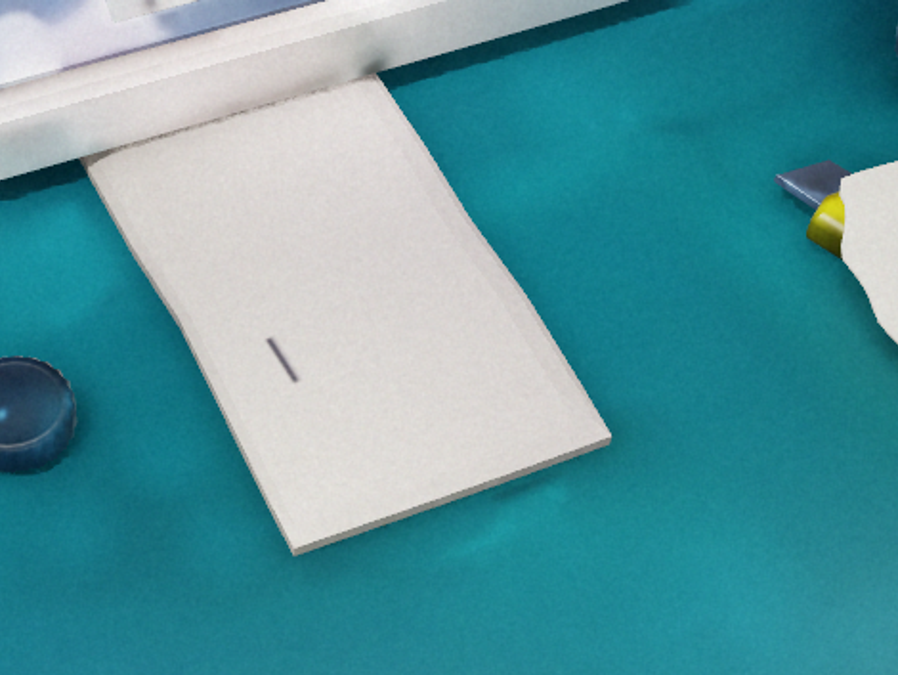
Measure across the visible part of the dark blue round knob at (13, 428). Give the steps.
True size ≈ 3.2 cm
Opposite edges: (13, 355), (13, 472)
Apparent size = 472 − 355 = 117 px
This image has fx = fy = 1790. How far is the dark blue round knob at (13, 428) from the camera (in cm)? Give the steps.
Depth = focal length × true size / apparent size = 1790 × 3.2 / 117 = 49.0 cm
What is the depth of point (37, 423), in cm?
46.5
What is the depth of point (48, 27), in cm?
50.1
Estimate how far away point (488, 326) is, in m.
0.49
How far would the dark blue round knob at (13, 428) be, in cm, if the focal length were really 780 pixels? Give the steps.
Depth = focal length × true size / apparent size = 780 × 3.2 / 117 = 21.3 cm
